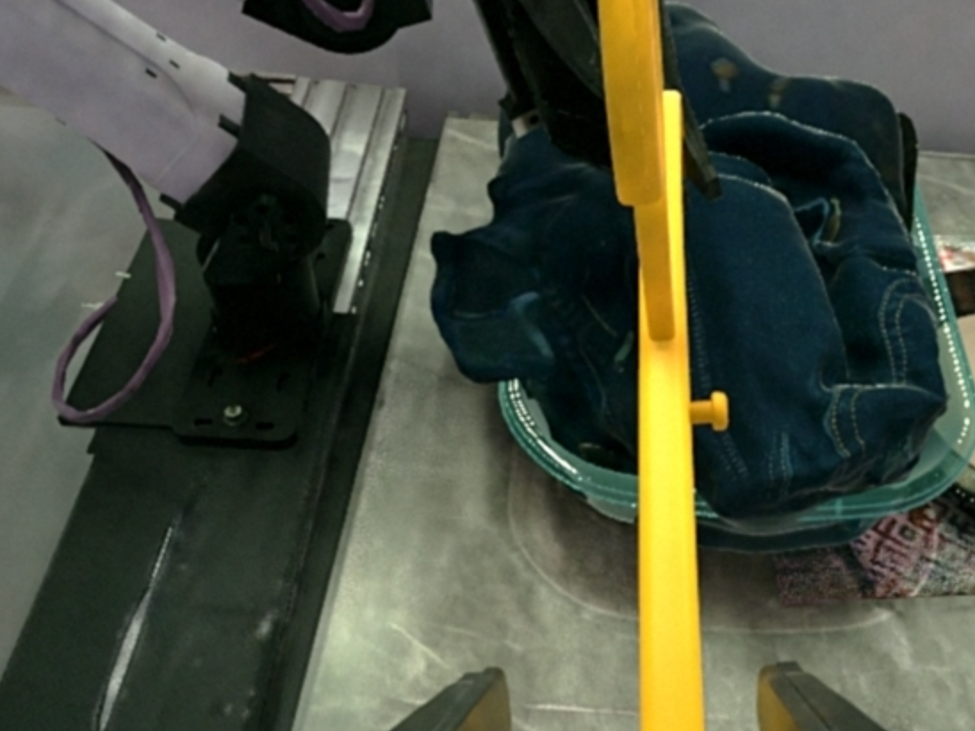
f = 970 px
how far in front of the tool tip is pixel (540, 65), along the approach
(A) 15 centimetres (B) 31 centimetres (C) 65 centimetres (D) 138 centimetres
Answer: (B)
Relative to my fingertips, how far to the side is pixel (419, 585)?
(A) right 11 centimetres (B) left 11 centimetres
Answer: (B)
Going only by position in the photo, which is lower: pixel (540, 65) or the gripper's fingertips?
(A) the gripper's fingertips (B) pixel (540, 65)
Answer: (A)
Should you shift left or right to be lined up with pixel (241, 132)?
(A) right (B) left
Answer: (B)
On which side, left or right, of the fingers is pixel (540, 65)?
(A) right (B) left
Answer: (B)
